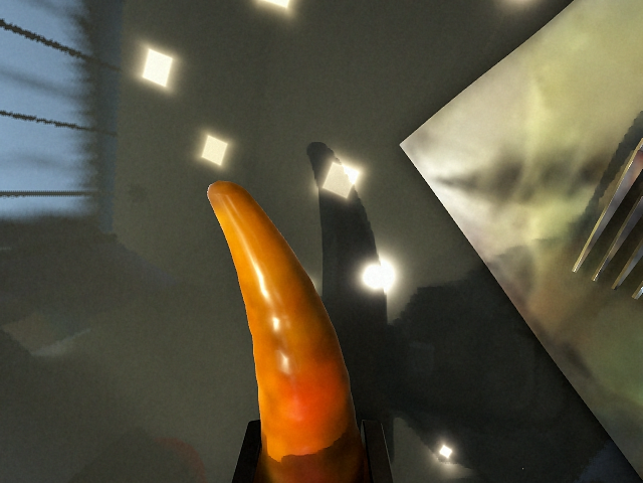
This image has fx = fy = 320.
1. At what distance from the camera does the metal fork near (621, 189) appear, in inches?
3.6in
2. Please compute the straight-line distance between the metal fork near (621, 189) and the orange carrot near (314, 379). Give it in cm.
9.9cm
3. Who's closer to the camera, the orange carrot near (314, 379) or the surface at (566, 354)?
The orange carrot near (314, 379)
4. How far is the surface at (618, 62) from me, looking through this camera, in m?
0.098m
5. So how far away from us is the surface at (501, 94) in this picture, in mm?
107mm
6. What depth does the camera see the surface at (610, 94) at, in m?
0.100m
